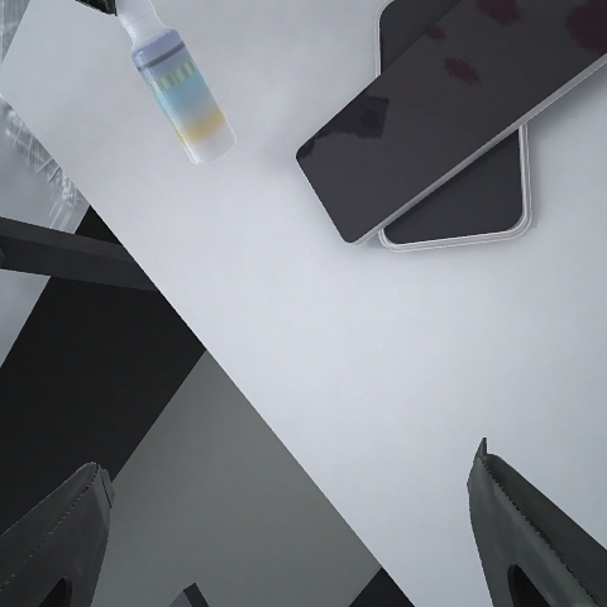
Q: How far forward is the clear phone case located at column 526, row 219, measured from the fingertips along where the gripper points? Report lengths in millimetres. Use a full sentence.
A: The remaining forward travel before the fingers are even with the clear phone case located at column 526, row 219 is 142 millimetres.
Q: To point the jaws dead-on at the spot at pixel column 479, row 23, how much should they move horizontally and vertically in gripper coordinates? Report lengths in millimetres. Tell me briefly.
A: The gripper should go 94 millimetres right and 86 millimetres up.
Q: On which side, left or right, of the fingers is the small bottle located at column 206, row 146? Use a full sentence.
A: Aligning the TCP with the small bottle located at column 206, row 146 requires a shift to the left.
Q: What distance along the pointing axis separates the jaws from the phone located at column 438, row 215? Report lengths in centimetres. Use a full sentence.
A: Depth-wise, along the approach, the phone located at column 438, row 215 lies in front of the fingers by 16.4 centimetres.
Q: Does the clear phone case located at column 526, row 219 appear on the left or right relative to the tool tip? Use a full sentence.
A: To reach the clear phone case located at column 526, row 219, the hand has to go right.
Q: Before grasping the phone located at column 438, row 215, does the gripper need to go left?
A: nope
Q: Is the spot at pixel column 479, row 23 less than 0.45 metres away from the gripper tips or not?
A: yep
